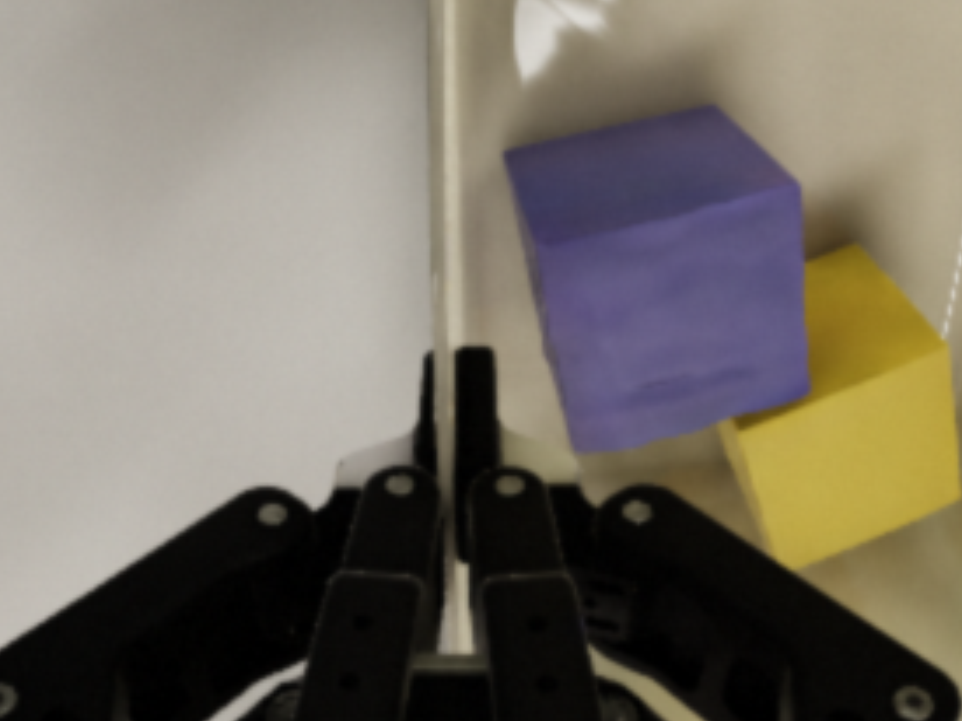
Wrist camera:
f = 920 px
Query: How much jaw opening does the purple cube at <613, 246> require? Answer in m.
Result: 0.063 m
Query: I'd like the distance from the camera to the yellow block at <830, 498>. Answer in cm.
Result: 23.5 cm
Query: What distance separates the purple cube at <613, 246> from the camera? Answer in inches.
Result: 7.7 in
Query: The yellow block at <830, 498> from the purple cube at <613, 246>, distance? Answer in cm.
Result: 10.2 cm
